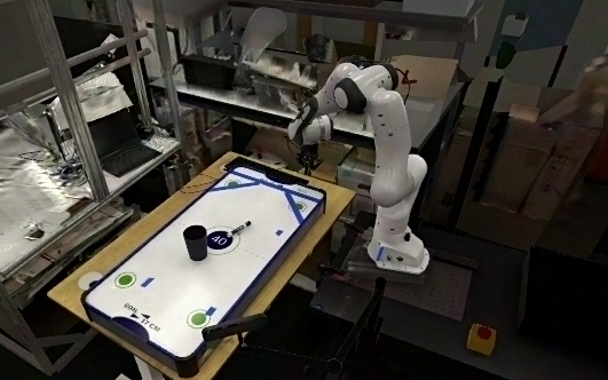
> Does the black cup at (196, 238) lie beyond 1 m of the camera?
yes
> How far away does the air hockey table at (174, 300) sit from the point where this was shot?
Around 1.46 m.
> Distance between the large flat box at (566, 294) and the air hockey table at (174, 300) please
Roughly 1.32 m in a straight line.
